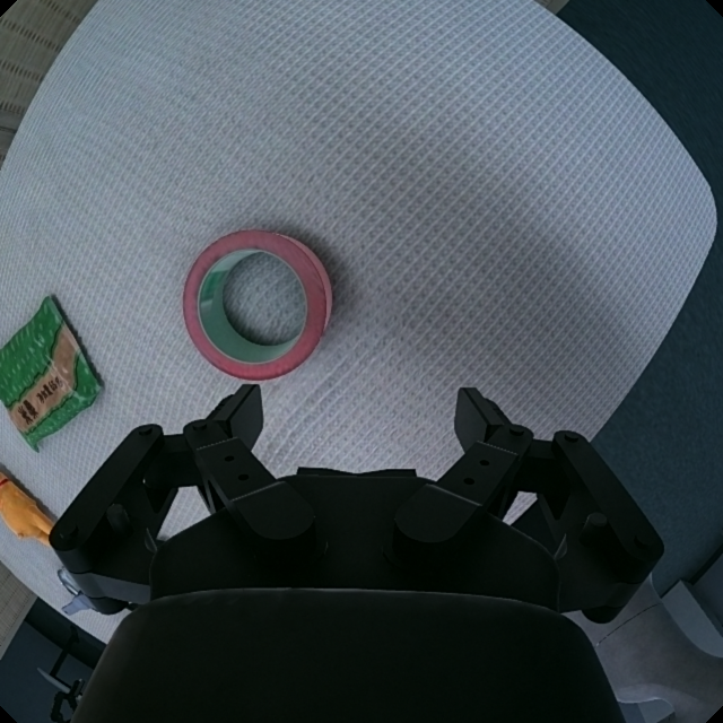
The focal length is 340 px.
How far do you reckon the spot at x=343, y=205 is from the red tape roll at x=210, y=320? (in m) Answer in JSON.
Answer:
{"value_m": 0.134}
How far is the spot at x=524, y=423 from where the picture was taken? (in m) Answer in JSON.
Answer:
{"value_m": 0.301}
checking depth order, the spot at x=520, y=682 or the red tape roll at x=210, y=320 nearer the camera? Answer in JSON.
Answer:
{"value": "spot at x=520, y=682"}
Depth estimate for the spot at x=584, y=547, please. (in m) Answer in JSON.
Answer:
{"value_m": 0.060}
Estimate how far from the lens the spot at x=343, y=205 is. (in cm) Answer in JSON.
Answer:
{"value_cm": 24.4}
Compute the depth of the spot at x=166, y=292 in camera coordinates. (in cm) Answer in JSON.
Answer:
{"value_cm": 26.2}
